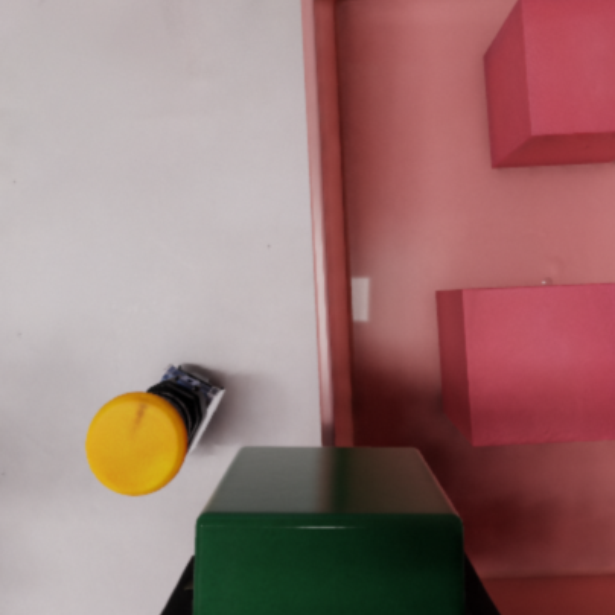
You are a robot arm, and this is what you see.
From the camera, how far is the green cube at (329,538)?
~102mm
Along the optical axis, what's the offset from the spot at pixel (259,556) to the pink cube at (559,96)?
~103mm
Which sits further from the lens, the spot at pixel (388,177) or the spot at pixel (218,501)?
the spot at pixel (388,177)
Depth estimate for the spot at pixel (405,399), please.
~272mm
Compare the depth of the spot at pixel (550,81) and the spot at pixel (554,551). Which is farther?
the spot at pixel (554,551)
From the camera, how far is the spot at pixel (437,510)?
~105mm
